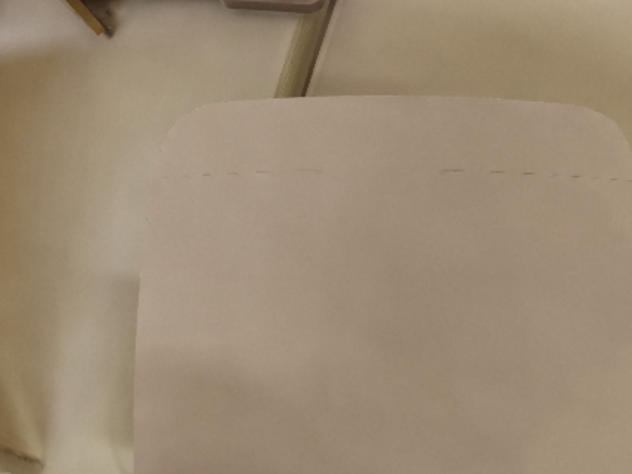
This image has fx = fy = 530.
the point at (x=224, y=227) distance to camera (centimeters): 13.5
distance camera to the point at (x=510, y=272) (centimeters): 12.2
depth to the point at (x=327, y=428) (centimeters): 11.7
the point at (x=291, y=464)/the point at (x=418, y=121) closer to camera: point at (x=291, y=464)
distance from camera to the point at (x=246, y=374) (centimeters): 12.3
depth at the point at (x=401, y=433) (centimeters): 11.4
